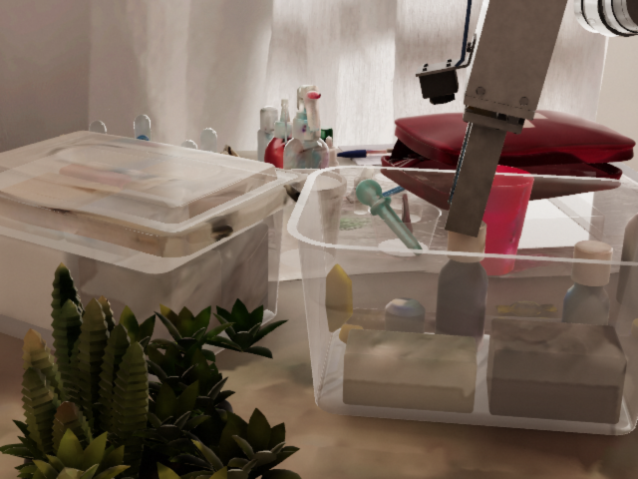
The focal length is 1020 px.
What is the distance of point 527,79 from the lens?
606 millimetres

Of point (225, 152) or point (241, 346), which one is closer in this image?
point (241, 346)

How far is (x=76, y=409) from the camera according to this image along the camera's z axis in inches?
18.31

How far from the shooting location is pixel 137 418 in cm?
49.8

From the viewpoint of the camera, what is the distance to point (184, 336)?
58.5cm

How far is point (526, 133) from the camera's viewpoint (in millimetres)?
989

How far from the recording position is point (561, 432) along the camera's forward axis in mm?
645

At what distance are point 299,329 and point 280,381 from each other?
0.084m

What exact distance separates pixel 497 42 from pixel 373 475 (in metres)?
0.265

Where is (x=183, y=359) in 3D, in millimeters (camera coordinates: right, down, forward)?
(-74, 66, 558)

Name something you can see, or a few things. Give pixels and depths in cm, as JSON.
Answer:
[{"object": "green plant", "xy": [105, 378], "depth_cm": 50.3}]

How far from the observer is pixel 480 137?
661mm

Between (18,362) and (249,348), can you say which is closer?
(249,348)

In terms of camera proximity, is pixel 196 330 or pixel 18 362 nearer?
pixel 196 330

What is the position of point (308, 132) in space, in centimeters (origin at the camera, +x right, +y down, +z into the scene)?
(-1.0, -10.1, 96.1)

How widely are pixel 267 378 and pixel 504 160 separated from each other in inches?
14.69

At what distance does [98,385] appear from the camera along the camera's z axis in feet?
1.683

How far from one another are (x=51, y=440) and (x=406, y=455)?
0.227 m
